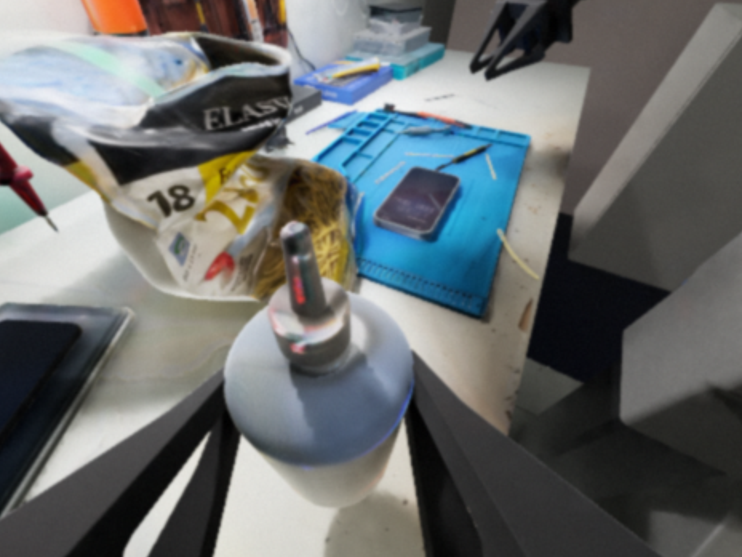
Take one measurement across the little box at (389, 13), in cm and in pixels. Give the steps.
Real size ≈ 13.0 cm
Edge pixels: (369, 13), (420, 13)
Apparent size = 420 − 369 = 51 px
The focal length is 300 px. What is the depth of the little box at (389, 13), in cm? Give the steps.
Distance from the camera = focal length × real size ÷ apparent size = 300 × 13.0 ÷ 51 = 76.5 cm
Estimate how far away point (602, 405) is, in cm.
44.9
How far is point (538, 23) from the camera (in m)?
0.38
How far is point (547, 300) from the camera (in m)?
1.28
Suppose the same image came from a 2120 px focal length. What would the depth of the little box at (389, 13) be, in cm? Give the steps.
Distance from the camera = focal length × real size ÷ apparent size = 2120 × 13.0 ÷ 51 = 540.4 cm
